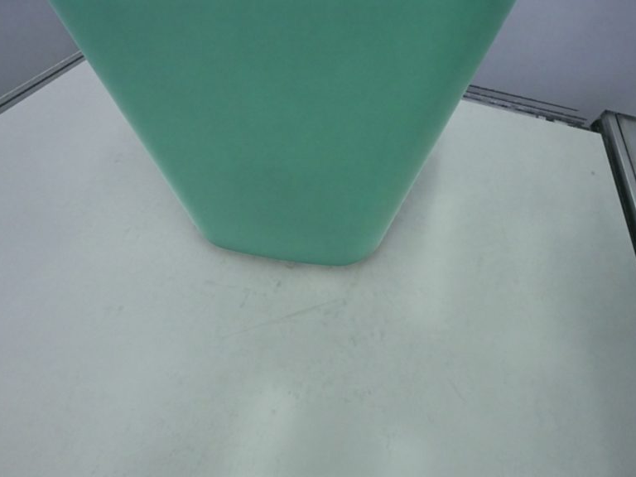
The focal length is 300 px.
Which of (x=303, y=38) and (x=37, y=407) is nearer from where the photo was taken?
(x=303, y=38)

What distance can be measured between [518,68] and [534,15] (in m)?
0.064

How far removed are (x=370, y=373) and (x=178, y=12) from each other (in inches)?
8.98

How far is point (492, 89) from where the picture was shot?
45.4 centimetres

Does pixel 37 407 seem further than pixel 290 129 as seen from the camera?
Yes

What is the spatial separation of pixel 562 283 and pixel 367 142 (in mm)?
253

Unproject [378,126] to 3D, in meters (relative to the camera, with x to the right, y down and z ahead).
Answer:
(0.026, -0.049, 0.129)

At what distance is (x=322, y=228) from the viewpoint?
0.206m

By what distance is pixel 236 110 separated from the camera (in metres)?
0.128

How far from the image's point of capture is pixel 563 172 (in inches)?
13.63

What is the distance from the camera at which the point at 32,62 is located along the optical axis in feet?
1.270

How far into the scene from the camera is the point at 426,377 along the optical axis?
0.219 meters

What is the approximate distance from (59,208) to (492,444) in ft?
1.336

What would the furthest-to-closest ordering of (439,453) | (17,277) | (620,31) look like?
(620,31) → (17,277) → (439,453)

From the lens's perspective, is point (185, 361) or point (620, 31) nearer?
point (185, 361)

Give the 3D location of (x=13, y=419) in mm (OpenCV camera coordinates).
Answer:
(-196, 117, 194)

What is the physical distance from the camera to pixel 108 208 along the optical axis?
0.938 ft

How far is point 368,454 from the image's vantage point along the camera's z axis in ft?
0.632

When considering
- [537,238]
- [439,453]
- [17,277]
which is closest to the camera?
[439,453]

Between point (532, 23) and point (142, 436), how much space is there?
59.3cm

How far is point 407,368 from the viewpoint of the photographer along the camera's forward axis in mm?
222

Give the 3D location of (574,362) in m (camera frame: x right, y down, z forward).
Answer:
(0.201, 0.097, 0.230)

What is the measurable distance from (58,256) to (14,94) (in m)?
0.283
